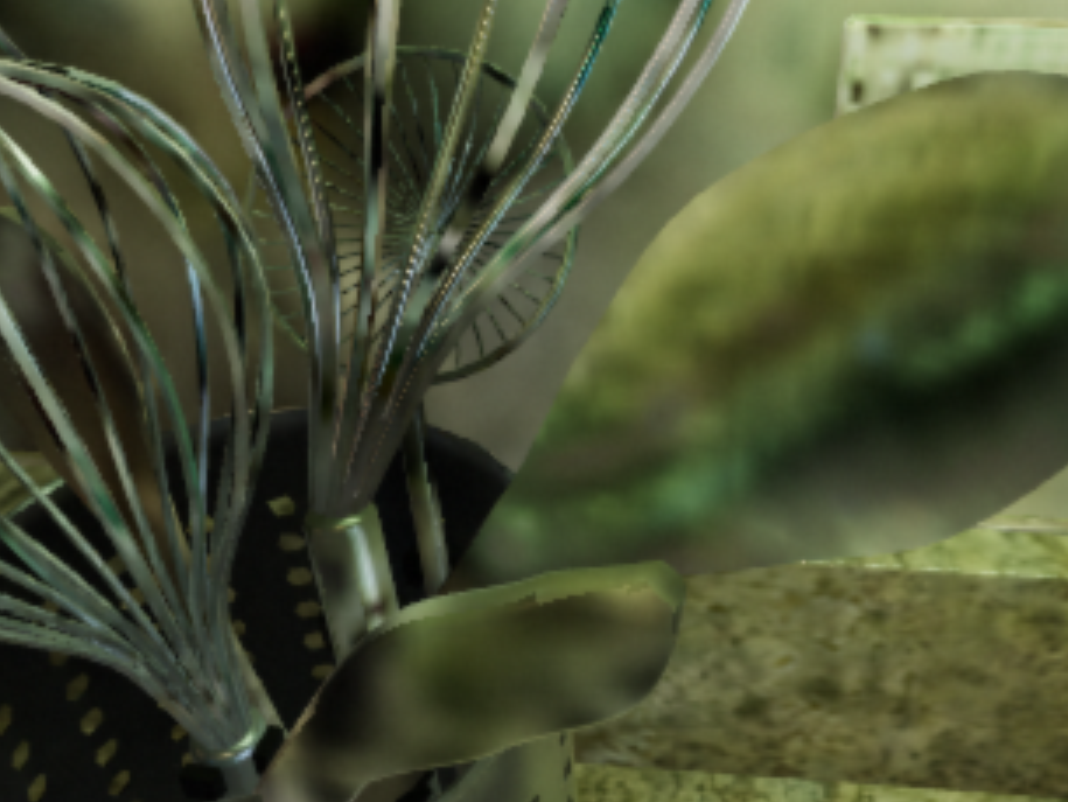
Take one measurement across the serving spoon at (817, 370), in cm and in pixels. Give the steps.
Real span ≈ 5.4 cm
Edge pixels: (748, 161), (878, 552)
Apparent span = √((878 - 748)² + (552 - 161)²) = 412 px
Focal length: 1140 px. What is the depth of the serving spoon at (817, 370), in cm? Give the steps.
Distance = focal length × real span / apparent span = 1140 × 5.4 / 412 = 14.9 cm
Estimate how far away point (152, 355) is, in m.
0.138
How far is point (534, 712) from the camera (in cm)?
16.0
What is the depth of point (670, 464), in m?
0.159
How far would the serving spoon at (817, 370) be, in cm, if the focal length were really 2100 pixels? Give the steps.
Distance = focal length × real span / apparent span = 2100 × 5.4 / 412 = 27.5 cm
